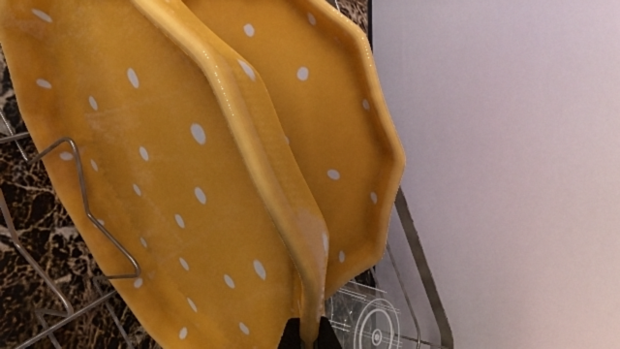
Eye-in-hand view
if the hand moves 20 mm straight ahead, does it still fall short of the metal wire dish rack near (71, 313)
yes
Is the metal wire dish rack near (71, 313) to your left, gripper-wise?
yes
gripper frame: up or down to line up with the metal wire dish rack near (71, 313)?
down
